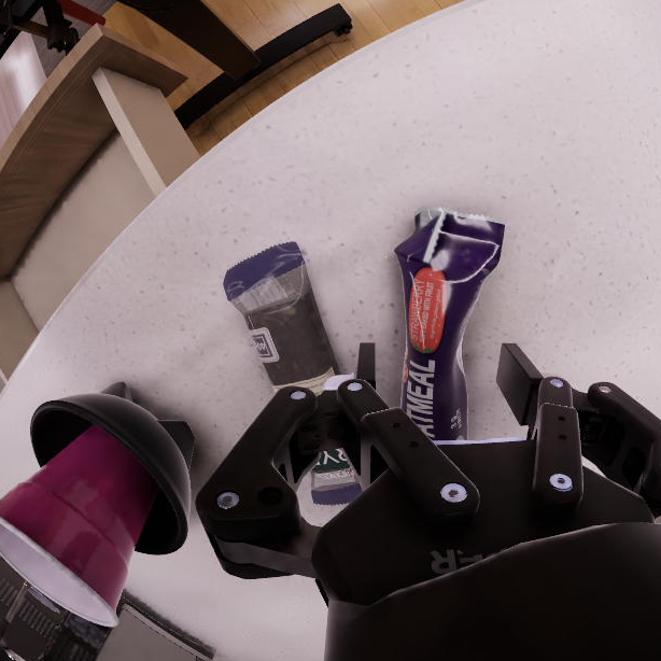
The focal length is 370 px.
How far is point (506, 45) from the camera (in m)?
0.141
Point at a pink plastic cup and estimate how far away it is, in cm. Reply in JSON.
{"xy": [99, 514], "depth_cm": 13.1}
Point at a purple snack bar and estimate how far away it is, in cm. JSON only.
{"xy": [444, 251], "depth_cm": 15.5}
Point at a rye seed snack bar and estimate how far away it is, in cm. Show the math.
Pixel: (254, 290)
Edges: (250, 335), (319, 312)
Apparent size = sqrt((319 - 250)**2 + (335 - 312)**2) = 73 px
Real size ~ 3.7 cm
Distance from the camera = focal length * real size / apparent size = 370 * 3.7 / 73 = 18.8 cm
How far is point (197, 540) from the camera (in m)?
0.265
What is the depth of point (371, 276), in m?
0.184
